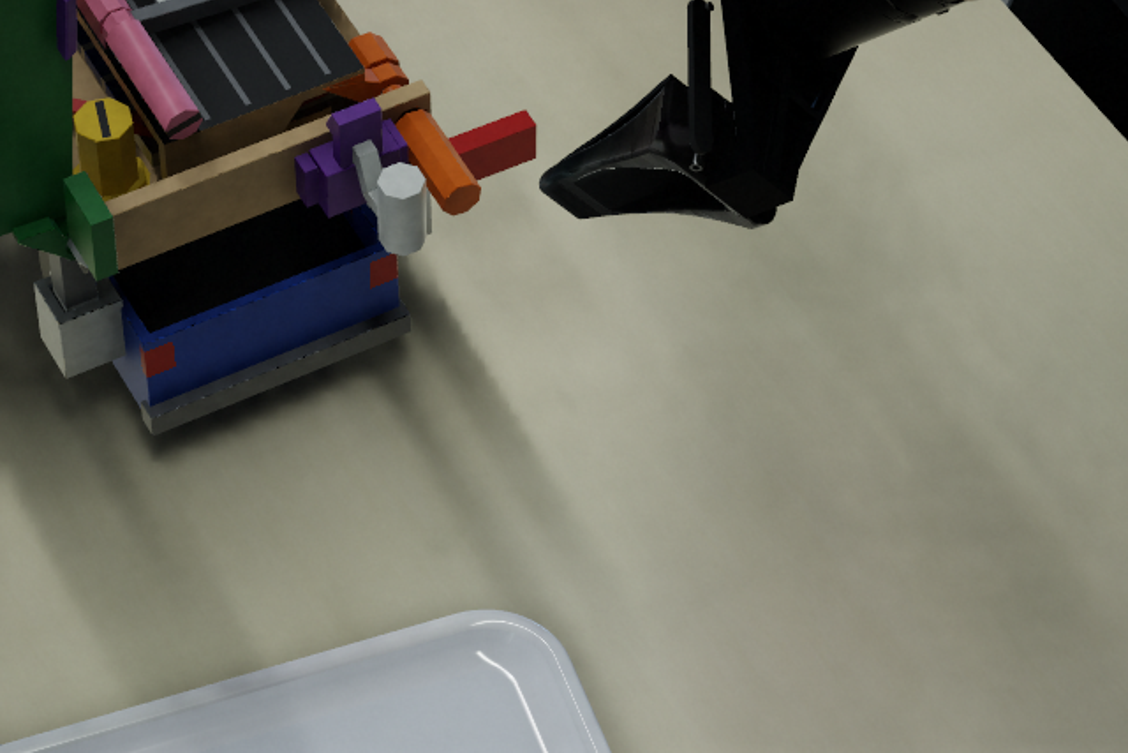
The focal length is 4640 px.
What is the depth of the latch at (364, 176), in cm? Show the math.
Real span ≈ 5.3 cm
Edges: (331, 115), (407, 255)
Apparent span = sqrt((407 - 331)^2 + (255 - 115)^2) = 159 px
Distance = focal length * real span / apparent span = 4640 * 5.3 / 159 = 154.7 cm
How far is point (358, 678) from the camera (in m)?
1.585
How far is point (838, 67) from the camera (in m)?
1.456
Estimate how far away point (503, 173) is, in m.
1.747
